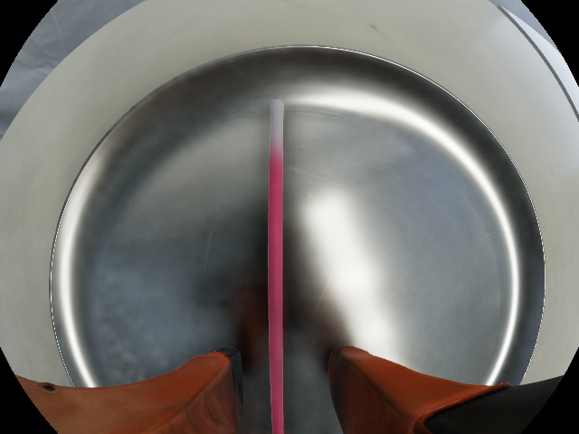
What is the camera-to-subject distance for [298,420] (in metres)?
0.063

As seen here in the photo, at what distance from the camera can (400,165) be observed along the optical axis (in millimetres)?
78

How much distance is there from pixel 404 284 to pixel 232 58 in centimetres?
11.0

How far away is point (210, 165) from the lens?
0.078m

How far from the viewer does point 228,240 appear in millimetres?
74

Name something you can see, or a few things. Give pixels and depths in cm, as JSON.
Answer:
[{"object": "pink thin stick", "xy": [278, 164], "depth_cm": 7.0}]

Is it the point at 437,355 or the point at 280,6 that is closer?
the point at 437,355

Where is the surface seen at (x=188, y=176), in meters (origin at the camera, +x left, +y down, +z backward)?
(0.039, -0.016, -0.077)

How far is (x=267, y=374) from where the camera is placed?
6.7 cm

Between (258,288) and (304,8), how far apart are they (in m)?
0.164

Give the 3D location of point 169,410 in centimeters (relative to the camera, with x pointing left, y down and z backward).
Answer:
(1.9, 3.0, -2.1)

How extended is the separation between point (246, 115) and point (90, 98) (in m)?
0.128

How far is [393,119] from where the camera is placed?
0.079 meters

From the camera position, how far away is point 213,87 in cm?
7.5

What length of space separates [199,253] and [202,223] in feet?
0.036

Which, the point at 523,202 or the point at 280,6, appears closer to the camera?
the point at 523,202

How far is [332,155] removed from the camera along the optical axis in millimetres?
78
